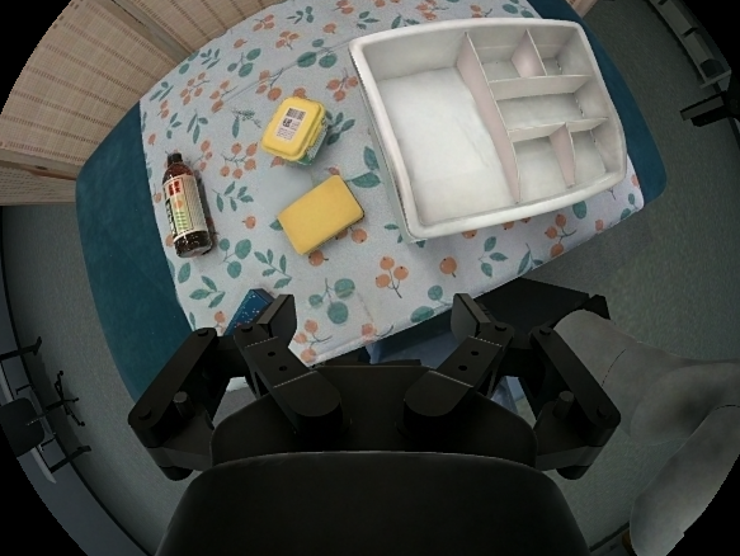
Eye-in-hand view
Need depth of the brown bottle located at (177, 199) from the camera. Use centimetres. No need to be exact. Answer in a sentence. The brown bottle located at (177, 199) lies at roughly 37 cm from the camera.
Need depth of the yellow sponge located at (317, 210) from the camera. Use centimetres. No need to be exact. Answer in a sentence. The yellow sponge located at (317, 210) lies at roughly 38 cm from the camera.
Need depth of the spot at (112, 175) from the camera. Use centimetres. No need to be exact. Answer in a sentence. The spot at (112, 175) lies at roughly 45 cm from the camera.
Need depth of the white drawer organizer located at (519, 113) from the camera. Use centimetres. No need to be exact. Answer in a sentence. The white drawer organizer located at (519, 113) lies at roughly 19 cm from the camera.
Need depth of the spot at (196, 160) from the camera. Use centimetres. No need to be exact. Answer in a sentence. The spot at (196, 160) lies at roughly 43 cm from the camera.
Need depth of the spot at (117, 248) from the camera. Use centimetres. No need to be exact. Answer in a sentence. The spot at (117, 248) lies at roughly 47 cm from the camera.
